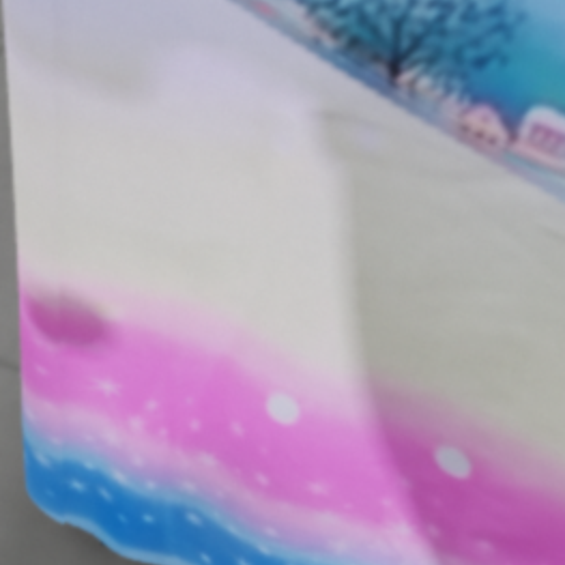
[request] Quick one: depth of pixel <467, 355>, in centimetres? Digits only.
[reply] 58.9
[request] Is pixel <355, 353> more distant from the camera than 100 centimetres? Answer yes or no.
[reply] no
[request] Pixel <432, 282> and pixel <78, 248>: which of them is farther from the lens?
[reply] pixel <78, 248>
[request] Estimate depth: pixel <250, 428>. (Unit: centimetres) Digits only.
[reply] 72.4
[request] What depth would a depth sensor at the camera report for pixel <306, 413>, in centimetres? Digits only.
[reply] 67.9
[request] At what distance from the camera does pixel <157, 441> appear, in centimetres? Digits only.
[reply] 78.7
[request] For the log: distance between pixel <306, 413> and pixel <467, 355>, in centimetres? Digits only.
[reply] 13.9
